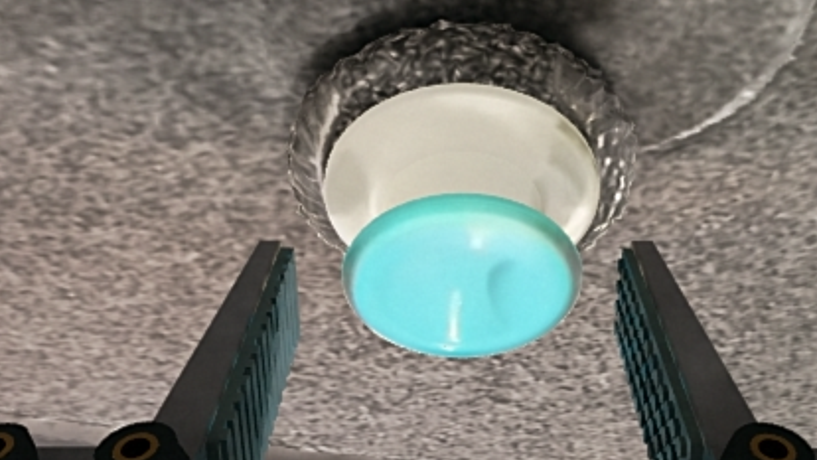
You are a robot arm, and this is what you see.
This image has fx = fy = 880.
Grasp planning: width of the round scrubber at x=429, y=200?
Options: 48mm | 74mm
Answer: 74mm
Estimate the camera's range to the round scrubber at x=429, y=200.
Options: 825mm | 181mm | 386mm | 1760mm
Answer: 181mm
